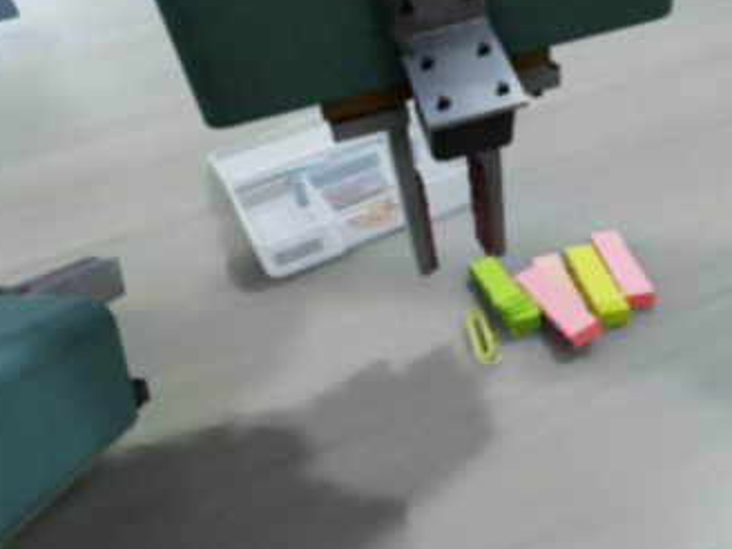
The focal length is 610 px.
**Question:** Does the spot at (x=355, y=422) fall at a range of less than 0.57 meters from the camera? Reply YES or NO.
**Answer:** YES.

**Question:** Tell me the distance between the spot at (x=355, y=422) and the spot at (x=719, y=400). Use meters.
**Answer:** About 0.135 meters apart.

**Question:** How much distance separates the camera from the spot at (x=545, y=420)? Use meters.
**Answer:** Looks like 0.225 meters.

**Question:** Of the two, the spot at (x=719, y=400) and the spot at (x=692, y=291), which one is farther back?
**Answer:** The spot at (x=692, y=291) is further away.

**Question:** which is deeper the spot at (x=148, y=83) or the spot at (x=7, y=157)
**Answer:** The spot at (x=148, y=83), by depth.

